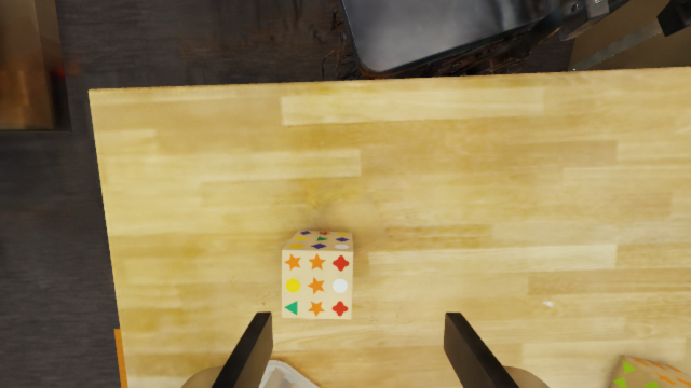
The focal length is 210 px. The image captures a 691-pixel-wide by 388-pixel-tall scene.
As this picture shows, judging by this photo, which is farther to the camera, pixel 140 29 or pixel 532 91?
pixel 140 29

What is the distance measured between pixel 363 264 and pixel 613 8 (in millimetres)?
536

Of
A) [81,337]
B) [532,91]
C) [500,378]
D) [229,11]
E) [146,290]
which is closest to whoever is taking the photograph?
[500,378]

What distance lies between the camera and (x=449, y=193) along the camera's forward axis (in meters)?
0.213

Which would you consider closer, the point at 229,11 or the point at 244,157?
the point at 244,157

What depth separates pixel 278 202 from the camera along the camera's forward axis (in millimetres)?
215

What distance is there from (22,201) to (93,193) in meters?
0.341

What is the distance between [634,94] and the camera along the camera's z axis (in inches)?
8.00

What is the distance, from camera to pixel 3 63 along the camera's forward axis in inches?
33.18

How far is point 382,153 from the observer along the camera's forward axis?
210 millimetres

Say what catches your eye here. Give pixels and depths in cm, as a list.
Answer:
- multicolour puzzle cube (327, 293): 16.3 cm

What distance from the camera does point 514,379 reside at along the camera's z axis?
2.79 inches

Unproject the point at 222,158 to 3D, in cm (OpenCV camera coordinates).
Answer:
(-12.6, -3.6, 21.1)

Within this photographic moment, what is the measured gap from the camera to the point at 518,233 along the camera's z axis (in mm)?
216

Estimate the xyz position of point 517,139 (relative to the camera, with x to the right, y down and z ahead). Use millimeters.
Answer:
(174, -55, 208)

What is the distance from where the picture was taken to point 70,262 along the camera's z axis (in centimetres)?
98.3

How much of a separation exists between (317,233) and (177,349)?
209mm

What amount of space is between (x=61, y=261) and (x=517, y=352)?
1729 millimetres
